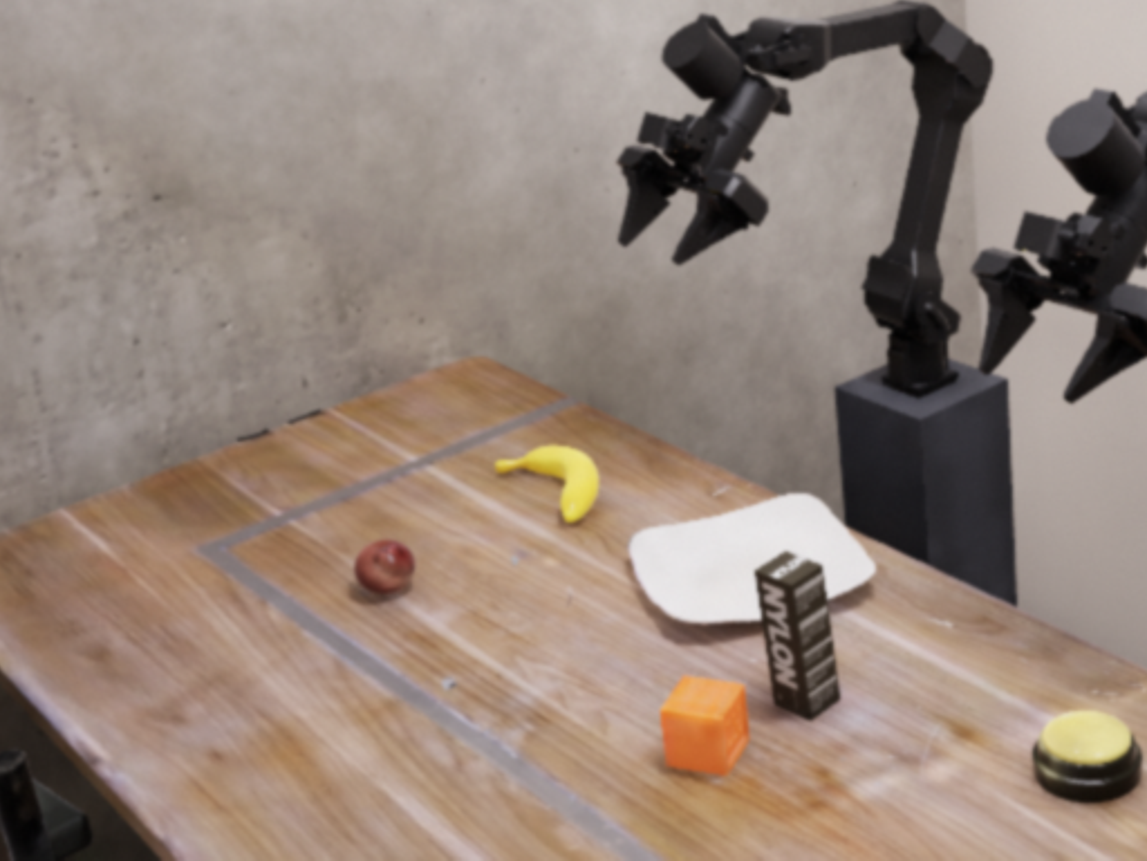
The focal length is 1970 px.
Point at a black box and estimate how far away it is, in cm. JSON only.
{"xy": [798, 631], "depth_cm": 163.2}
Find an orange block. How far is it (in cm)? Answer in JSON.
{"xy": [711, 745], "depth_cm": 159.9}
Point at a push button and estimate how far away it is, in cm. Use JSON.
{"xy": [1112, 761], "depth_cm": 151.3}
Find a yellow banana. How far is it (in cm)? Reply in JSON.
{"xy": [581, 471], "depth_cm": 207.7}
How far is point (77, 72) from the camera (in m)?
2.11
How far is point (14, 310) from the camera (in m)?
2.14
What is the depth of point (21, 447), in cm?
218.4
